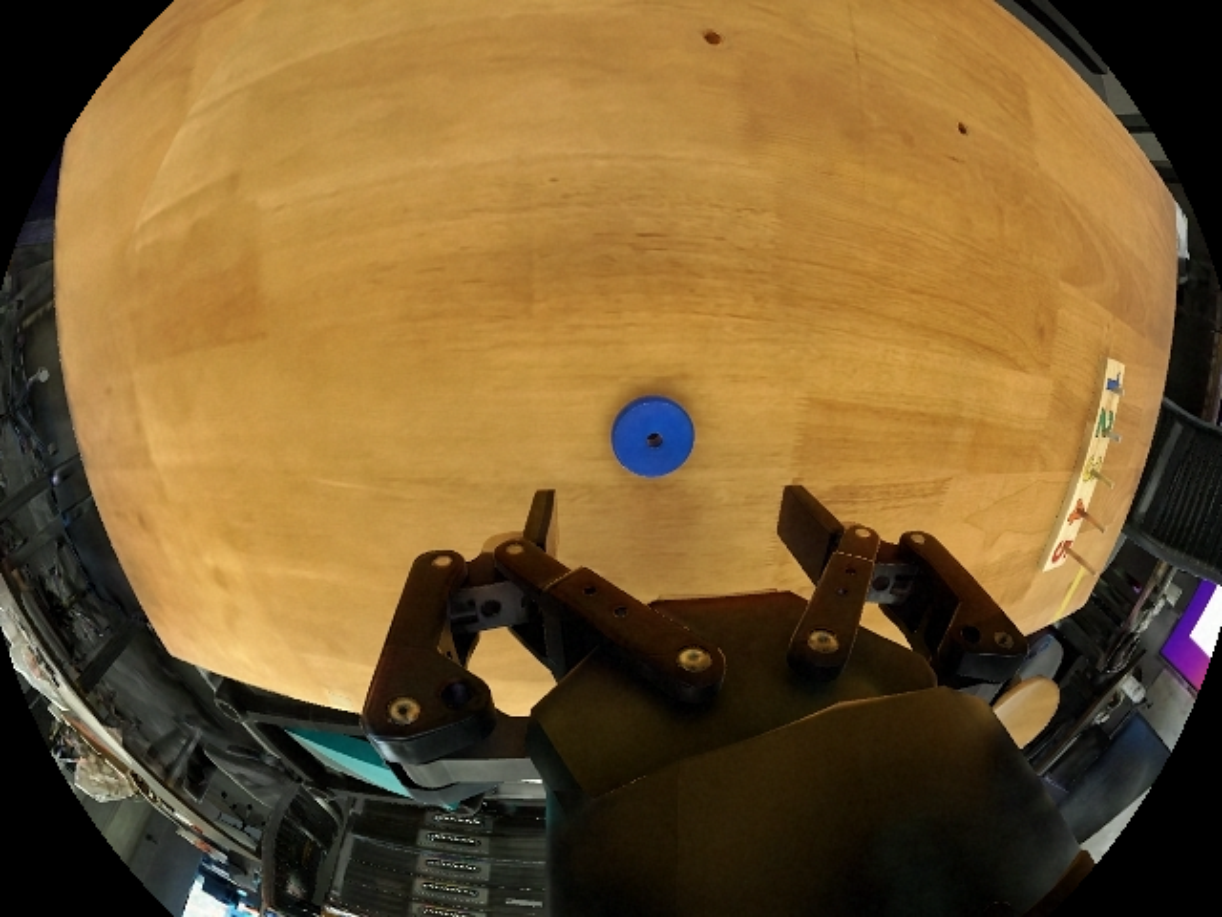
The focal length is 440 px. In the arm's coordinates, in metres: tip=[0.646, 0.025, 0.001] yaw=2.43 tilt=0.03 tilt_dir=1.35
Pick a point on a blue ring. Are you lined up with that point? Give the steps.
Blue ring: at (676, 428)
Spot straight below the gripper: (655, 466)
Error right in the picture ≈ 0.010 m
Error up in the picture ≈ 0.018 m
Picture right, in the arm's axes = (cos(yaw), sin(yaw)) = (cos(2.43), sin(2.43)) = (-0.757, 0.653)
Picture up, in the arm's axes = (-sin(yaw), cos(yaw)) = (-0.653, -0.757)
Move = error right × picture right + error up × picture up = 0.010 × (-0.757, 0.653) + 0.018 × (-0.653, -0.757) = (-0.019, -0.007) m
Target = tip + move = (0.646, 0.025) + (-0.019, -0.007) = (0.627, 0.018) m
Length of the move = √((-0.019)² + (-0.007)²) = 0.02025 m
Lined up (within 0.02 m)? 0.02025 ≥ 0.02, so no
